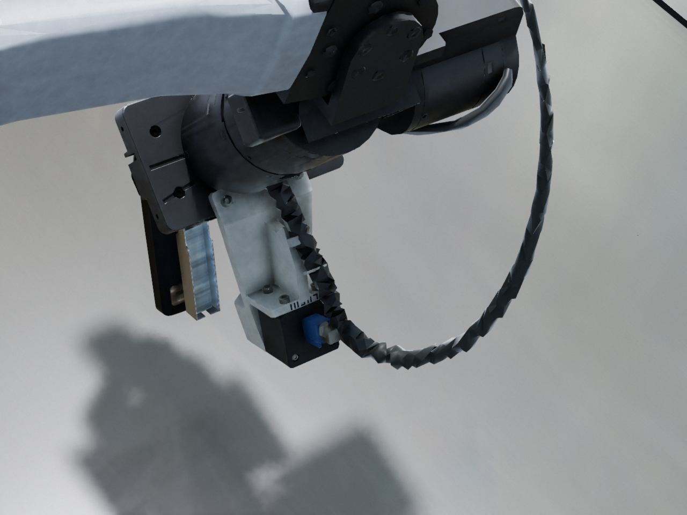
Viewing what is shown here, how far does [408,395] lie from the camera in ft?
3.37

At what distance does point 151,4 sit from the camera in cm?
60.1

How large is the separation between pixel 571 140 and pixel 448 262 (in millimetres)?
141

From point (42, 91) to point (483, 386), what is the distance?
50.1 cm

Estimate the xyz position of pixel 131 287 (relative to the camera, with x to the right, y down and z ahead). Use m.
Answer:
(-0.130, 0.018, 1.040)

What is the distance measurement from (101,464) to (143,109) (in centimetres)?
25.6

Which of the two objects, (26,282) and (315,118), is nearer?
(315,118)

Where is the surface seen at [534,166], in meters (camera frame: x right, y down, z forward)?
(0.128, -0.061, 1.141)

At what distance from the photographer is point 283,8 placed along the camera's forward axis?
63.0 centimetres

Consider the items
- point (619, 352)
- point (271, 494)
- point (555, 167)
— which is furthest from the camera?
point (555, 167)

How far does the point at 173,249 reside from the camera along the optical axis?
93.2cm

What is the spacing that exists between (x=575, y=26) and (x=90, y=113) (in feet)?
1.17

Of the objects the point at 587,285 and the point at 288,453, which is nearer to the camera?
the point at 288,453

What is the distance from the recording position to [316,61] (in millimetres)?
665

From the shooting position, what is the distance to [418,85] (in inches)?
29.38

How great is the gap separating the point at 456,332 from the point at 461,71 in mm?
329

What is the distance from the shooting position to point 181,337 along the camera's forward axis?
3.366ft

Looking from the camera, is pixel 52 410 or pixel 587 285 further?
pixel 587 285

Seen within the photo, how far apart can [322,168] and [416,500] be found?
244 mm

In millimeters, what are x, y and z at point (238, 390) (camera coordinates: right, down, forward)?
(-63, 79, 1012)

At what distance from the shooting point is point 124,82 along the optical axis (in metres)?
0.62

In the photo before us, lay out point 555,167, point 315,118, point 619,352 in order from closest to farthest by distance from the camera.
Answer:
point 315,118 → point 619,352 → point 555,167

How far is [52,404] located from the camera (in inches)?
38.89
